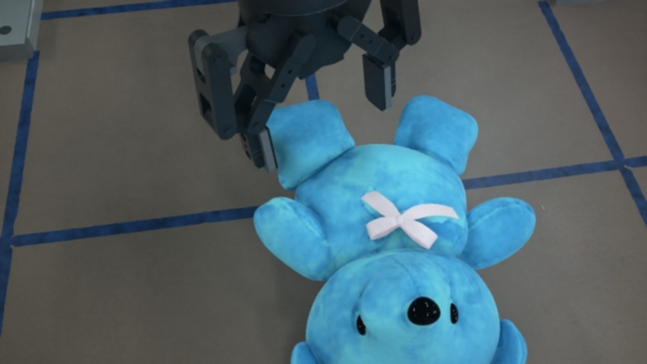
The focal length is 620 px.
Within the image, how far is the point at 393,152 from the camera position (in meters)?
0.399

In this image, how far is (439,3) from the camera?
1.996 ft

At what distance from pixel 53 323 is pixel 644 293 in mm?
419

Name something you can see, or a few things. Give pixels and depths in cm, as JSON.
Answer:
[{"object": "blue plush bear", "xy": [381, 312], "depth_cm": 31.8}]

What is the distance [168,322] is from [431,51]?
0.334 m

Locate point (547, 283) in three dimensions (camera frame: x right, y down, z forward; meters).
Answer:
(0.162, 0.074, 0.449)

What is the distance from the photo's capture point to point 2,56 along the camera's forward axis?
1.819 feet

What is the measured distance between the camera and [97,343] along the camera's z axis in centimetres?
42.1

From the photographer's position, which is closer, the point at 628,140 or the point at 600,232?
the point at 600,232

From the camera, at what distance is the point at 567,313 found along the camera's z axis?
1.433 feet

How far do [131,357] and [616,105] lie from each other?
0.445m

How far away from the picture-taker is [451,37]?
22.97 inches

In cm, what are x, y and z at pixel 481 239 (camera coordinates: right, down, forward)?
(9.8, 3.6, 38.3)

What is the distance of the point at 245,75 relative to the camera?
0.366m

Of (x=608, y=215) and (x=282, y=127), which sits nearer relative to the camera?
(x=282, y=127)

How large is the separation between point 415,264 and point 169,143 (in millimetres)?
264

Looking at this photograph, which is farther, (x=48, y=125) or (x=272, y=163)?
(x=48, y=125)

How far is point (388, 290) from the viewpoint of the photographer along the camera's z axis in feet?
1.052
